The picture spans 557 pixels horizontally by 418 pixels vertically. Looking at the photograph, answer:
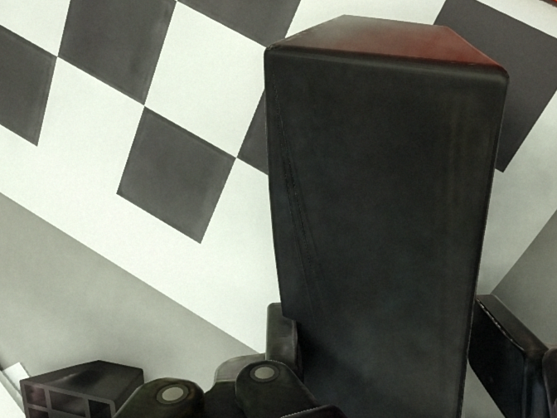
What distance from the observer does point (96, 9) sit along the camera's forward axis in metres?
0.207

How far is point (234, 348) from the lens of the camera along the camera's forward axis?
0.240 m

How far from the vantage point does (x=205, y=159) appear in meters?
0.212

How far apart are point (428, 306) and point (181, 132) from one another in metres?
0.123

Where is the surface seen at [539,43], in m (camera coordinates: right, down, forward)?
(0.074, -0.047, 0.160)

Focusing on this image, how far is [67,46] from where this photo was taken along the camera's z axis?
0.216m

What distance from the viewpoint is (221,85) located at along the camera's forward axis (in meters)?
0.199

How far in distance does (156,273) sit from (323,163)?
13.7 cm

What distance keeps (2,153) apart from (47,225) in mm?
36

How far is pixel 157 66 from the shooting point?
206 mm

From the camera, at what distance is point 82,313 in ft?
0.869

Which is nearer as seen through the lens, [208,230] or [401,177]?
[401,177]

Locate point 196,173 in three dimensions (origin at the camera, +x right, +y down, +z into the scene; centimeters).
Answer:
(-3.1, -1.3, 21.5)

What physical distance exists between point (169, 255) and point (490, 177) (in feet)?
0.514

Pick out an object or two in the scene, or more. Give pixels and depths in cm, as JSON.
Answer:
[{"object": "black box", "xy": [371, 260], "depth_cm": 12.4}]

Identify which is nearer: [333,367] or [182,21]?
[333,367]

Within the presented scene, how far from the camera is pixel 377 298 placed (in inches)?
5.02

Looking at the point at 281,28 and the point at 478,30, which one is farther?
the point at 281,28
